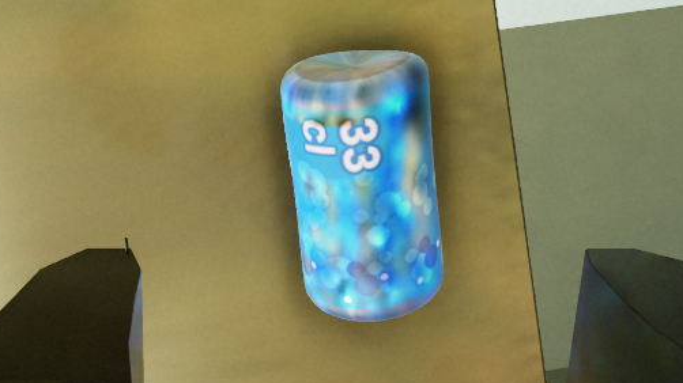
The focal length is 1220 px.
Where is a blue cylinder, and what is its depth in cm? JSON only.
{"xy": [374, 245], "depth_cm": 17.6}
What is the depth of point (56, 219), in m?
0.197
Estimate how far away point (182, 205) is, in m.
0.197
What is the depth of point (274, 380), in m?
0.207
